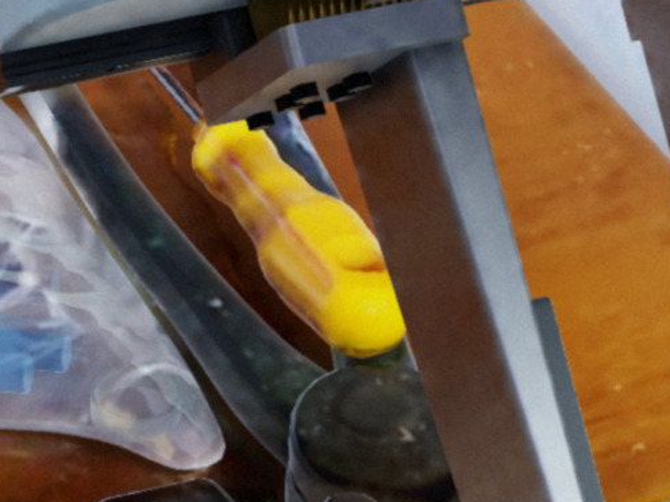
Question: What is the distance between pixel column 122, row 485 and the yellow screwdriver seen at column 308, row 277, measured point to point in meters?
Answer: 0.05 meters.

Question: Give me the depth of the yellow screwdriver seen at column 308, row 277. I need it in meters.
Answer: 1.27 meters.

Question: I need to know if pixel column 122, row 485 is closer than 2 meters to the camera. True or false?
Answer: True.

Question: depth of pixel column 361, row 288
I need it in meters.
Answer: 1.26 meters.

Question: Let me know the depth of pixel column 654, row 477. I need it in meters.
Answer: 1.27 meters.

